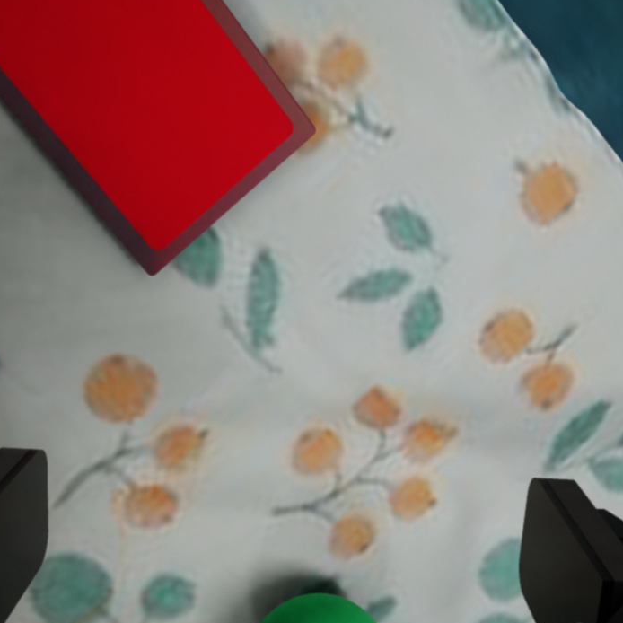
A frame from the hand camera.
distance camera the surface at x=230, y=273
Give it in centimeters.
32.2 centimetres
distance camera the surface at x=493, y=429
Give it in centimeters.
35.0 centimetres
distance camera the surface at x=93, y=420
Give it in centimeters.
32.6 centimetres
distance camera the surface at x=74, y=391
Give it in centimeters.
32.3 centimetres
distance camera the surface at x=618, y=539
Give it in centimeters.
11.8 centimetres
